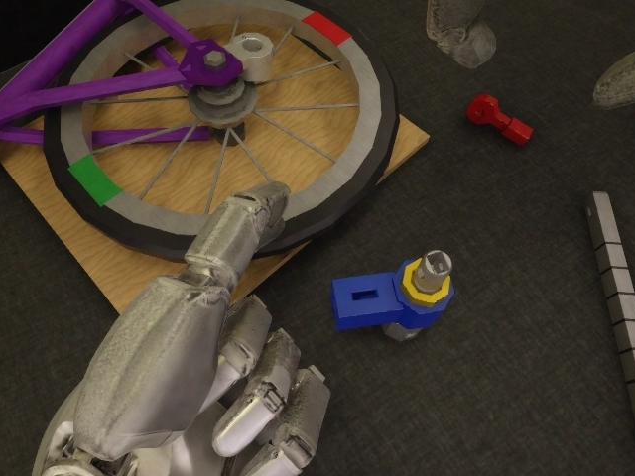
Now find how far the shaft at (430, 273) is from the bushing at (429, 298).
1.0 in
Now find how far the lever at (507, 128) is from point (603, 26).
7.9 in
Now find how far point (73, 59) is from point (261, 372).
12.7 in
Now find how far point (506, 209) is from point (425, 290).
6.4 in
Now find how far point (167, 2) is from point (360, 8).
8.0 in
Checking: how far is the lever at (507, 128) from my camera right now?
15.8 in
